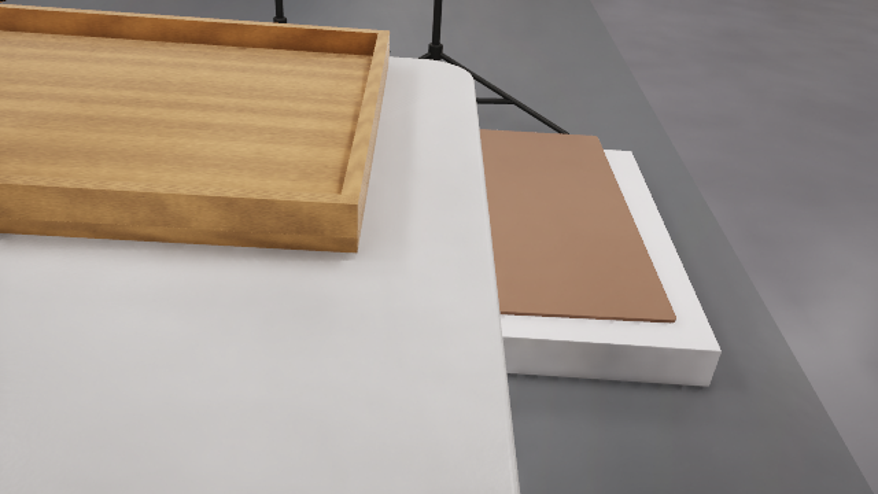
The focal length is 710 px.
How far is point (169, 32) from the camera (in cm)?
51.5
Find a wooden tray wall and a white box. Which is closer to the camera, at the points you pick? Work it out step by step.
Wooden tray wall: at (221, 216), depth ≈ 30.8 cm
White box: at (612, 342), depth ≈ 135.3 cm
Compare the depths: 30.8 < 135.3
Answer: wooden tray wall
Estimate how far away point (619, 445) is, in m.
1.265
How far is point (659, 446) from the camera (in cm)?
126.8
